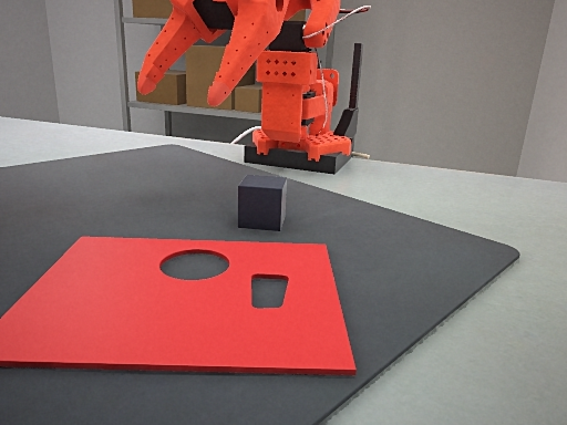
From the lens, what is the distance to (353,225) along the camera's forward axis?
1.097ft

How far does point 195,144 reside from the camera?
0.58 metres

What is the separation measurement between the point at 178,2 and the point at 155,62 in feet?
0.14

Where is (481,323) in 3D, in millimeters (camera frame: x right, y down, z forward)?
(95, 54, 227)

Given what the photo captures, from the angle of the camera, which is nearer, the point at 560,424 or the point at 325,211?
the point at 560,424

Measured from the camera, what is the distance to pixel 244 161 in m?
0.50

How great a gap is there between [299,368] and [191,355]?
43 millimetres

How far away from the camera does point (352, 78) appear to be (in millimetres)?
553

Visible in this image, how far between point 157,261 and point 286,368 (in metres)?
0.11

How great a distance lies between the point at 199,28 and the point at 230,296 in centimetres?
20.3

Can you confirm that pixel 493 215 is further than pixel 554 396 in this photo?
Yes

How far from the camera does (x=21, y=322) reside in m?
0.20

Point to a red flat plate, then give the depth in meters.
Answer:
(117, 309), 0.214 meters

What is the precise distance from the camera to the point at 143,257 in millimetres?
264

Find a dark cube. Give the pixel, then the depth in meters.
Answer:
[268,210], 0.313 meters

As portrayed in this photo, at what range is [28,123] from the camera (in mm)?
659

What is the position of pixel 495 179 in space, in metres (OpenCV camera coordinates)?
(0.216, -0.033, 0.479)

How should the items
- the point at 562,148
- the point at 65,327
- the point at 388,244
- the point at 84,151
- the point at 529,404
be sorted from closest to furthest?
the point at 529,404 < the point at 65,327 < the point at 388,244 < the point at 84,151 < the point at 562,148

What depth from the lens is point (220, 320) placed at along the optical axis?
0.685 ft
